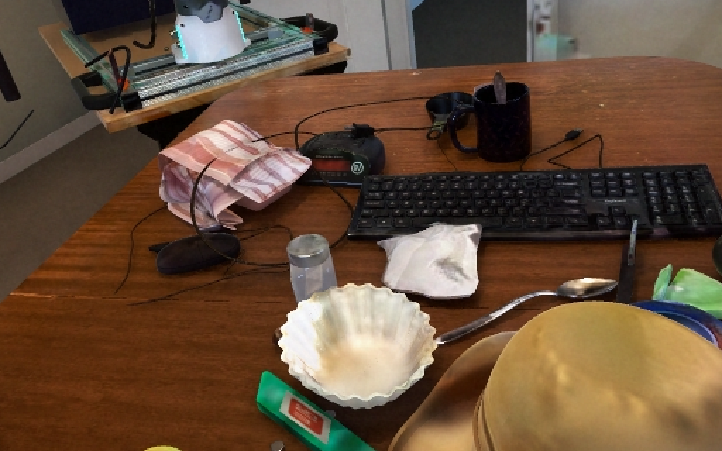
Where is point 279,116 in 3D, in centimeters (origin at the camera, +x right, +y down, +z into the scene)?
(-15.5, -20.9, 123.6)

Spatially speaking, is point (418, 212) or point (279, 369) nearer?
point (279, 369)

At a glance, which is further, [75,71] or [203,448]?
[75,71]

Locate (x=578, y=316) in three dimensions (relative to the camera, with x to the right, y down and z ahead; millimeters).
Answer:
(152, 64, 450)

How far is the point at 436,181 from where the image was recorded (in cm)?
88.1

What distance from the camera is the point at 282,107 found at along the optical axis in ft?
4.17

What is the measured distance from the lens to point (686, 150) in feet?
2.97

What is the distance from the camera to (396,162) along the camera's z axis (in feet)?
3.28

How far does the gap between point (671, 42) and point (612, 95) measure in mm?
1474

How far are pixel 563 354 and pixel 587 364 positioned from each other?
0.02 m

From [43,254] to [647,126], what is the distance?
227.1cm

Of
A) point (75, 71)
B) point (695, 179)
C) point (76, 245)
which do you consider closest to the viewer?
point (695, 179)

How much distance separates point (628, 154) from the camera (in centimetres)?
91.8

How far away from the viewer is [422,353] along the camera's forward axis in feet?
1.96

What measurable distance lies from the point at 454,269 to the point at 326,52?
102.8 cm

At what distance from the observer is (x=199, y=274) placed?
82.0 cm

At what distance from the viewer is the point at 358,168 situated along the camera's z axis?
0.94 m
